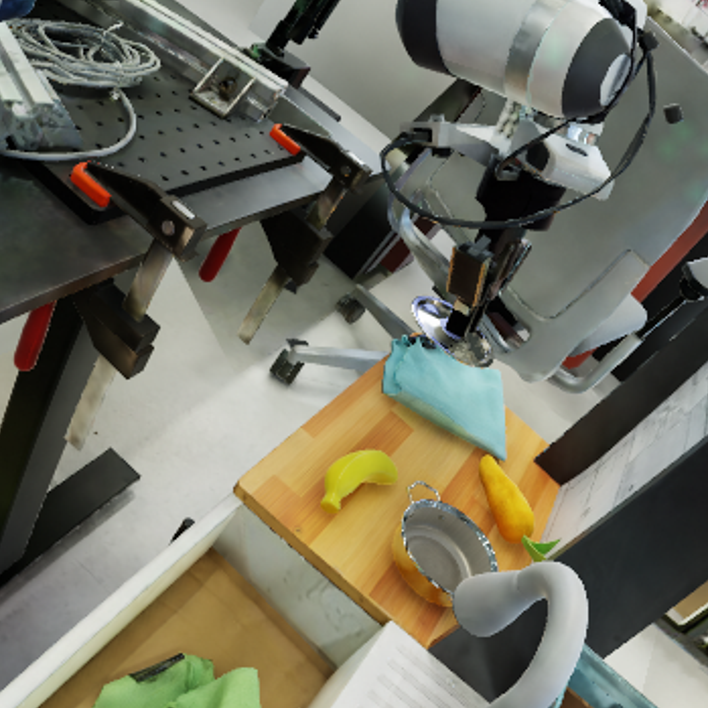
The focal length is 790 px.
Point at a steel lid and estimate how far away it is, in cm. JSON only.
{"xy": [461, 349], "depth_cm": 75.0}
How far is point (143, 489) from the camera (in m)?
1.273
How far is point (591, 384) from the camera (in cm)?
141.4
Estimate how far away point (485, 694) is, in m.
0.598
